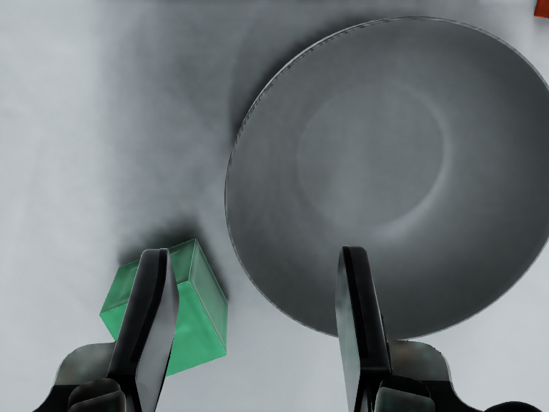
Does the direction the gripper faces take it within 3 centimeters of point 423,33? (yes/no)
no
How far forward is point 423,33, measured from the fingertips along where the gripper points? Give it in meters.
0.163
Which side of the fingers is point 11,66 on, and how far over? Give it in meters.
left 0.140
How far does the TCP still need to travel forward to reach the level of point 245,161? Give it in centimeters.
13.9
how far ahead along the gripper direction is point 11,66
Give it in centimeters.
17.6
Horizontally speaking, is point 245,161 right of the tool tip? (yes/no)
no
